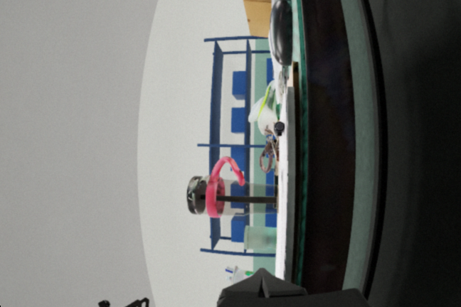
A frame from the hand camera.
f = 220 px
The forward offset of the clear bottle at pixel (255, 200) from the gripper's fingertips along the approach axis is 28.0 cm.
The lateral and vertical move bringing the gripper in line with the dark grey computer mouse at pixel (277, 35) is 2.0 cm to the right and 24.1 cm up.
As shown by the wrist cam, the gripper reaches the spot at pixel (344, 246) in aim by moving up.
From the end effector fingertips to the spot at pixel (323, 107) it is 14.8 cm.
